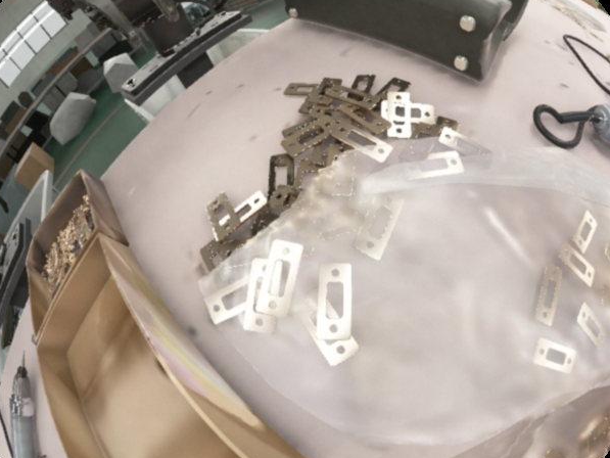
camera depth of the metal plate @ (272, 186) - 15 cm
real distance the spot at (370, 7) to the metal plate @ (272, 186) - 19 cm
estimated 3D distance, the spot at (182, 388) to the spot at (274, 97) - 21 cm
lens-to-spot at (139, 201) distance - 18 cm
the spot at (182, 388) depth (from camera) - 8 cm
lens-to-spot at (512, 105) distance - 15 cm
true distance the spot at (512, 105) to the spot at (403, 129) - 11 cm
